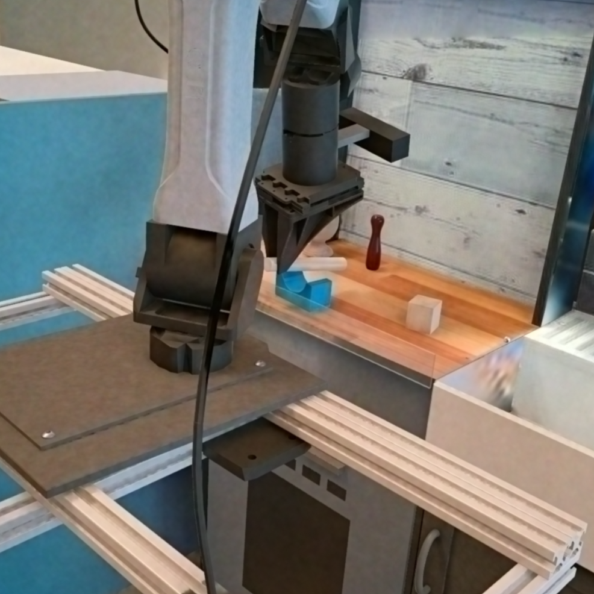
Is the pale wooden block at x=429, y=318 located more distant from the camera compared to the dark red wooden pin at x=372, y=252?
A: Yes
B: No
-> B
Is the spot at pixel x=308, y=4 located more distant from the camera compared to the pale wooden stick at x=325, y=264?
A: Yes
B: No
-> B
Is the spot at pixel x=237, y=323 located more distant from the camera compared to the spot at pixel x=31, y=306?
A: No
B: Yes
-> A
